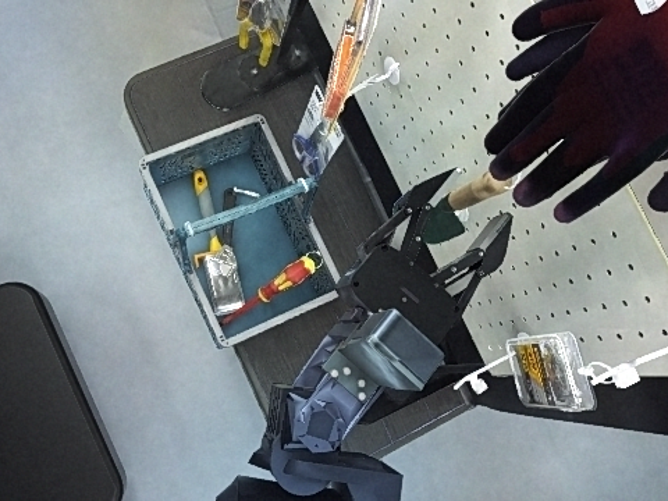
How far does the pliers at (x=273, y=22) lie from the point of view of this shot? A rough figure will do.
35 inches
How far does the surface at (x=636, y=112) lie from the point of view of this shot? A rough figure will do.
13 inches
How far does the clear package at (x=550, y=366) lie from the point of view of this shot? A rough figure will do.
22 inches
How far does the surface at (x=490, y=80) lie from the point of view of this shot? A rough figure will do.
24 inches
How far does the basket at (x=259, y=251) lie from the point of view of this shot? A rough figure will do.
44 inches
How far does the surface at (x=309, y=226) lie from the point of view of this shot? A rough figure will do.
39 inches
Give me the range from the camera to the surface at (x=20, y=368). A rough figure will do.
58 inches
